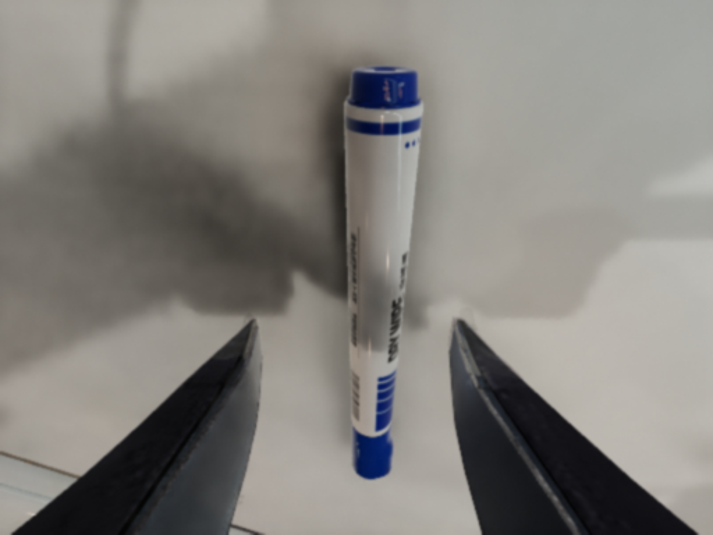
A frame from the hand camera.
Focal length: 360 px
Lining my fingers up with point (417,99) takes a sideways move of 1 centimeter right.
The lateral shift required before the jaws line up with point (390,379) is 1 centimeter right.
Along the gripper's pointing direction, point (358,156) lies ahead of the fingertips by 1 centimeter.
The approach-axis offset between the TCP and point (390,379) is 1 centimeter.
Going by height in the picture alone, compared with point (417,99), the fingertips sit lower.
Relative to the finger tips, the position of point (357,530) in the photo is lower.
